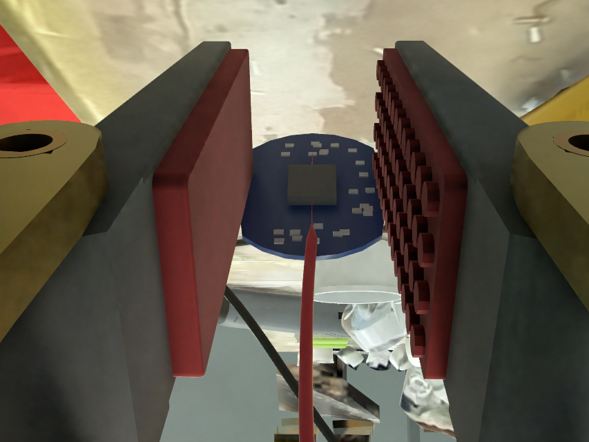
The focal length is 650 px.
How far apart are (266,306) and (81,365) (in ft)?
1.583

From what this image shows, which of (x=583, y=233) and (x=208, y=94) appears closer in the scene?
(x=583, y=233)

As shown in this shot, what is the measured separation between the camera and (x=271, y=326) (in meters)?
0.535

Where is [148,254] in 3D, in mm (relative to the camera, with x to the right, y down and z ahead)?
(-12, 3, 54)

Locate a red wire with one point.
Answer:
[307,339]

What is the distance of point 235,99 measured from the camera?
8.8 cm

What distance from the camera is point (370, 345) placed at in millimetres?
442

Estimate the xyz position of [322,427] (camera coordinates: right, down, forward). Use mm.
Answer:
(15, 106, 336)

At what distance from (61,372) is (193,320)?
16 mm

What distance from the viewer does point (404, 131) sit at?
0.232 ft

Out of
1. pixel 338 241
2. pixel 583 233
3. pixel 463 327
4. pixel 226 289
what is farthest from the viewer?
pixel 226 289

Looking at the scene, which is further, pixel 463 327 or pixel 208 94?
pixel 208 94

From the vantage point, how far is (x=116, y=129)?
0.209 ft

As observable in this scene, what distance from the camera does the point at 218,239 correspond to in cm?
7.3

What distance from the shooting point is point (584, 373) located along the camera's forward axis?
1.81 inches

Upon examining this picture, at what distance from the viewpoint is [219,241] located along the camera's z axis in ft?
0.241

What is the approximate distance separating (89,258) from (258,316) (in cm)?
48.3

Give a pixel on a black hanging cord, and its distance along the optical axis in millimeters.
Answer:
[250, 321], 349 millimeters
